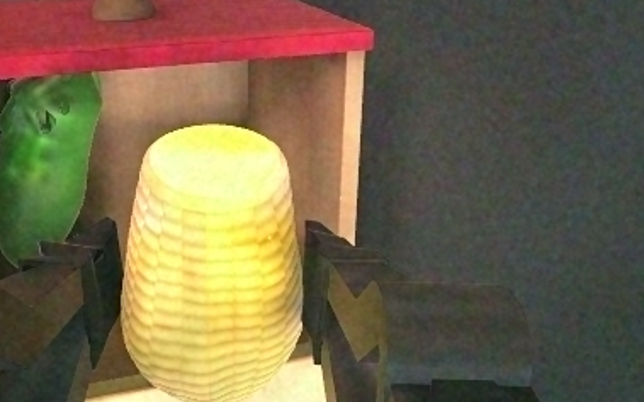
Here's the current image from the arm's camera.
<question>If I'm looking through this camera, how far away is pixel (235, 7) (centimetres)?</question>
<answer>25.6</answer>
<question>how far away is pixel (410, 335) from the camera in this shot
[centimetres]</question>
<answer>11.7</answer>
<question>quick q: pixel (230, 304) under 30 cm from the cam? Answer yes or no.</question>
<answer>yes</answer>
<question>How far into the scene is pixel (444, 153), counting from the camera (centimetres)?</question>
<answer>37.3</answer>
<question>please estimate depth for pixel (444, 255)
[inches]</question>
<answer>15.5</answer>
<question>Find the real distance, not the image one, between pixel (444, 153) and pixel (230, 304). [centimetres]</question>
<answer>22.1</answer>
